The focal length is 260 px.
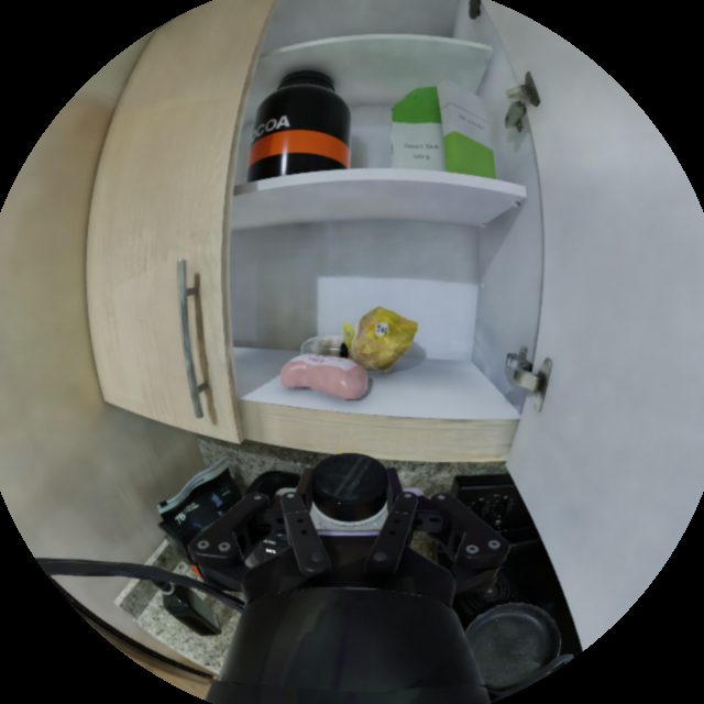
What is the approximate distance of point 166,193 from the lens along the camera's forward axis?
0.262 metres

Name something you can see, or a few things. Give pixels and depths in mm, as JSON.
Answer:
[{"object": "cabinet door", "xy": [161, 314], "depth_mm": 309}, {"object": "pink packet", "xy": [351, 382], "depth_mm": 337}, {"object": "dark green bottle", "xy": [184, 593], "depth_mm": 298}]

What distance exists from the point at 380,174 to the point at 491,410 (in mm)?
346

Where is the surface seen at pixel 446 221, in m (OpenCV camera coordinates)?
(0.191, -0.264, 0.460)

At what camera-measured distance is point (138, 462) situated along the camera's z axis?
1.572 feet

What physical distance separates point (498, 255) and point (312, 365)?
362 mm

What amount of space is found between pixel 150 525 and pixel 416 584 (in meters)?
0.829

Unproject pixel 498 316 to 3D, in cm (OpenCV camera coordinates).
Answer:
(25.0, -6.1, 39.3)

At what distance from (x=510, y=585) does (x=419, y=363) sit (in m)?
0.737

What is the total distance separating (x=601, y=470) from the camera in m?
0.118

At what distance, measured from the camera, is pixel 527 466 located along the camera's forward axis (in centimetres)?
23.3

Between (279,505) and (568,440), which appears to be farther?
(568,440)

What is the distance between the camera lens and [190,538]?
47.6cm

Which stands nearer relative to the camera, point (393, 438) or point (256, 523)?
point (256, 523)

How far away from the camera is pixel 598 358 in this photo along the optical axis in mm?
142

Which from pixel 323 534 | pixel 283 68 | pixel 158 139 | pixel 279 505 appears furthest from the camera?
pixel 283 68

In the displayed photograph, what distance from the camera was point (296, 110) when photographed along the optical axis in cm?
28.9

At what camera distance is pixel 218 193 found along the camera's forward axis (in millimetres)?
254
